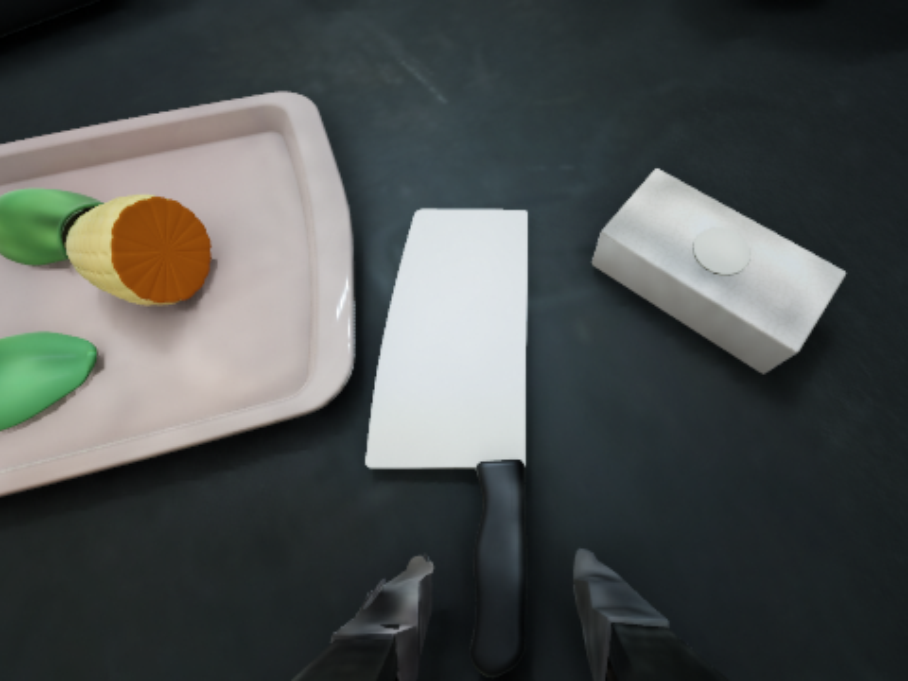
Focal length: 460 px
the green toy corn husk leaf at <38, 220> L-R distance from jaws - 17.6 cm left.
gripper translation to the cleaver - 1.8 cm left, 2.1 cm up, 3.8 cm forward.
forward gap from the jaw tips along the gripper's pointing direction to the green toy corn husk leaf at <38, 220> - 8.8 cm.
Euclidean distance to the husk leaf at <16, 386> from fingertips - 16.9 cm.
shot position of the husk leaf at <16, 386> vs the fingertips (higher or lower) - Higher.
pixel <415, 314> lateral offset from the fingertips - 3.1 cm left.
